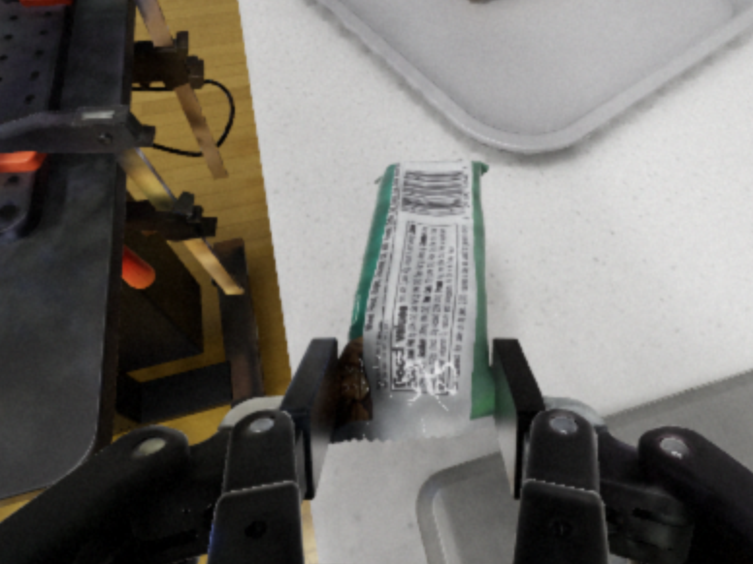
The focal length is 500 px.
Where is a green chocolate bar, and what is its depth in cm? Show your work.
Location: (435, 322)
Edge pixels: (353, 302), (486, 299)
Size in pixels = sqrt((486 - 353)^2 + (302 - 299)^2) = 133 px
True size ≈ 4.0 cm
Depth = focal length * true size / size in pixels = 500 * 4.0 / 133 = 15.0 cm
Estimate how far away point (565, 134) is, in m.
0.292
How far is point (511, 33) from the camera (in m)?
0.369
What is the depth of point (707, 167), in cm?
30.8
